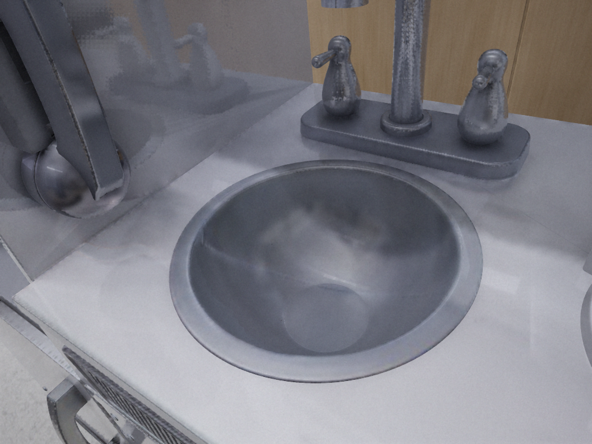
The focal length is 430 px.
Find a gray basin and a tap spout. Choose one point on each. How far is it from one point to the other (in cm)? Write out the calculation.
Gray basin: pixel (354, 264), depth: about 28.6 cm
Tap spout: pixel (413, 21), depth: about 24.1 cm
Difference in the image plane: about 14.3 cm
Depth difference = 28.6 - 24.1 = 4.5 cm
Straight-line distance = sqrt(difference in the image plane^2 + depth difference^2) = sqrt(14.3^2 + 4.5^2) = 15.0 cm
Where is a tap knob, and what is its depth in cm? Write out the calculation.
Position in the image: (491, 112)
Edges: (473, 143), (506, 54)
Size in pixels = sqrt((506 - 473)^2 + (143 - 54)^2) = 95 px
Real size: about 5.1 cm
Depth = focal length * real size / size in pixels = 430 * 5.1 / 95 = 23.1 cm
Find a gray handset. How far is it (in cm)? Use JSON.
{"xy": [58, 75], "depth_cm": 16.3}
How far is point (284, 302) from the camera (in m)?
0.28
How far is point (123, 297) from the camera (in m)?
0.21
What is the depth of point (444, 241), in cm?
23.4
